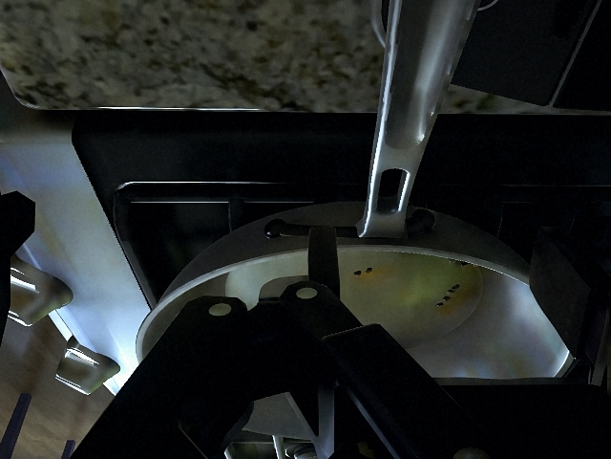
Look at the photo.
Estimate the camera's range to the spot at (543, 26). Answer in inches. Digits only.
7.4
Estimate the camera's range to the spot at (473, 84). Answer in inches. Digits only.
8.4
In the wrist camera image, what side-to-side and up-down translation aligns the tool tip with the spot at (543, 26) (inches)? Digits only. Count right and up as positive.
+1.6, +2.5
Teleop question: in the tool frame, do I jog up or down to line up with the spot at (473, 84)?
up
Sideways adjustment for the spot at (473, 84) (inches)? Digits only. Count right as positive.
+0.9
